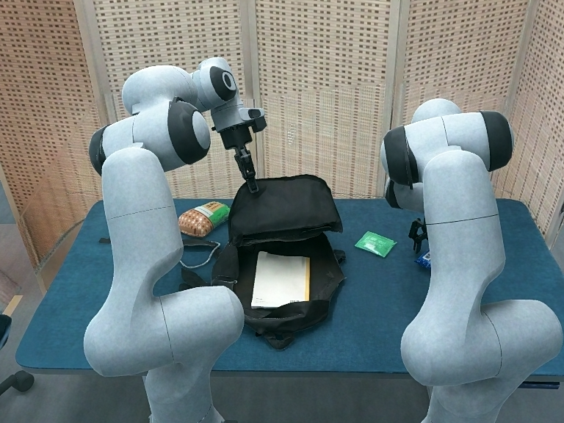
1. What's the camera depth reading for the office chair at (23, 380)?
That's 6.8 ft.
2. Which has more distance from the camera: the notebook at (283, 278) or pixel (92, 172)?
Probably pixel (92, 172).
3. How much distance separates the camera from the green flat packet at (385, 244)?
5.3 ft from the camera.
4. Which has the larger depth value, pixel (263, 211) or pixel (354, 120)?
Pixel (354, 120) is the farther one.
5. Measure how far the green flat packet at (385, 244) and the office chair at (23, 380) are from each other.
About 4.8 ft, straight-line.
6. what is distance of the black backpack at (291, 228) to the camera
I'd estimate 4.7 ft.
